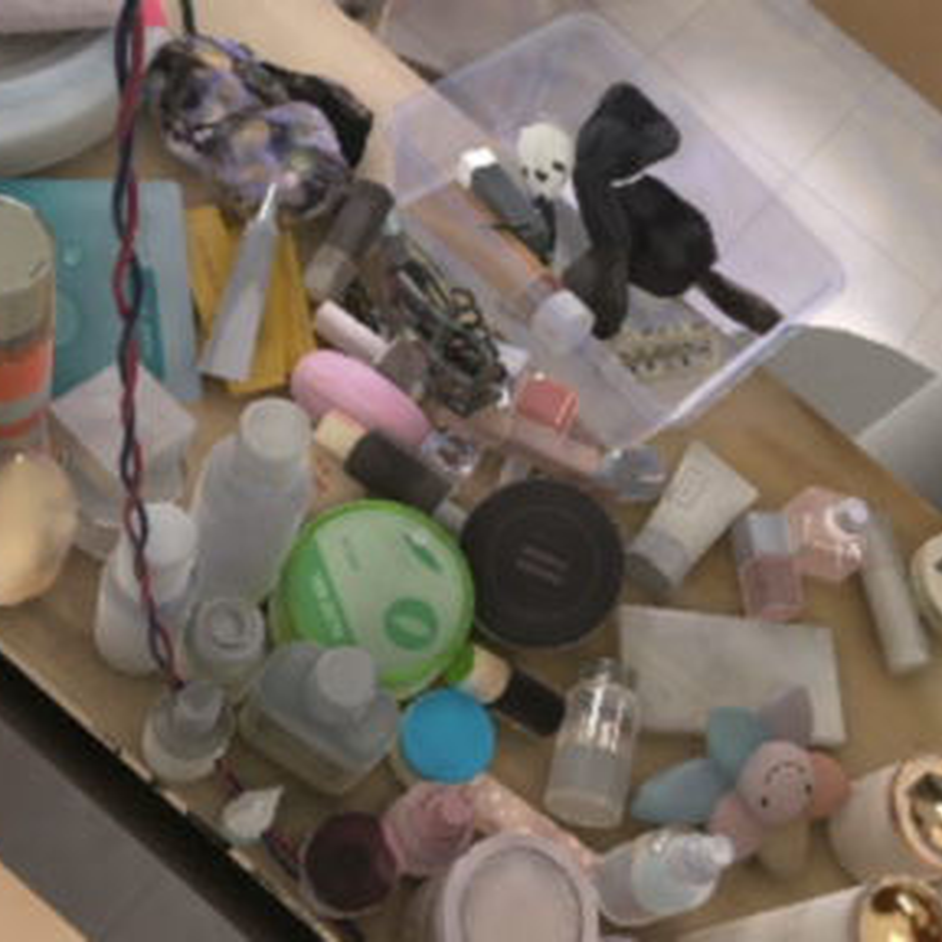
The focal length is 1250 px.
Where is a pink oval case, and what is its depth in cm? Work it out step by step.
Pixel: (341, 384)
Edge pixels: (291, 379), (421, 412)
Apparent span = √((421 − 291)² + (412 − 379)²) = 134 px
Real span ≈ 7.3 cm
Distance from the camera = focal length × real span ÷ apparent span = 1250 × 7.3 ÷ 134 = 68.1 cm
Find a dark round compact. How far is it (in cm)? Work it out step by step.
Pixel: (551, 547)
Edge pixels: (524, 477), (563, 647)
Apparent span = √((563 − 524)² + (647 − 477)²) = 174 px
Real span ≈ 9.3 cm
Distance from the camera = focal length × real span ÷ apparent span = 1250 × 9.3 ÷ 174 = 66.8 cm
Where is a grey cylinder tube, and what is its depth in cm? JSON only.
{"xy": [910, 642], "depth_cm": 74.4}
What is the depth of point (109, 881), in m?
1.219
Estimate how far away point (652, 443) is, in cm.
77.5
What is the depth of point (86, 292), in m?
0.667
